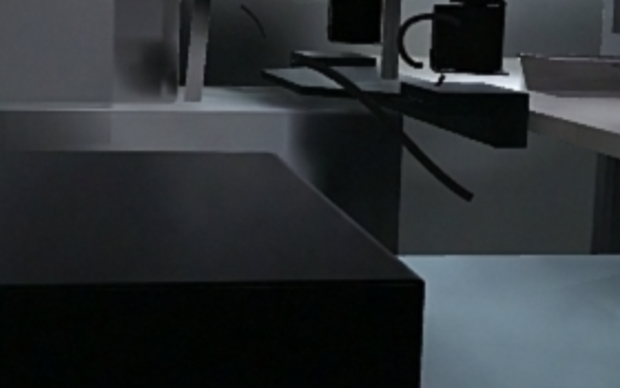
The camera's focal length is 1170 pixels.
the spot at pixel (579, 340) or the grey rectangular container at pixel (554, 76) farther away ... grey rectangular container at pixel (554, 76)
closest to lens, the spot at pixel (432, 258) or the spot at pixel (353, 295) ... spot at pixel (353, 295)
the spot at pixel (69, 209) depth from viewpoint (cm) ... 38.2
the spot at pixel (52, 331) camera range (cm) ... 29.0
